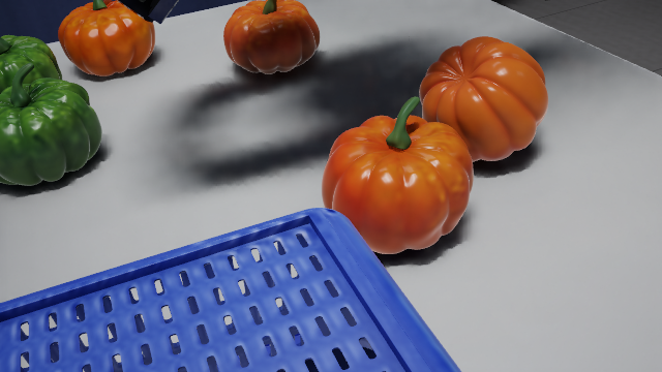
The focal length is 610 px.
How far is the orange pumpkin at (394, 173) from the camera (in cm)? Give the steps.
True span ≈ 7.9 cm
Edges: (347, 130), (453, 227)
Span in the image = sqrt((453 - 347)^2 + (227 - 130)^2) = 144 px
Distance from the camera = focal length * true span / span in the image = 610 * 7.9 / 144 = 33.5 cm
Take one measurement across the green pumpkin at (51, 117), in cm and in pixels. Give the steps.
True span ≈ 7.4 cm
Edges: (51, 78), (51, 181)
Span in the image = 181 - 78 = 103 px
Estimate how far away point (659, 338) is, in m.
0.28
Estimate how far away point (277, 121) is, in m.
0.47
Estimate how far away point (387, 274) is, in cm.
17.9
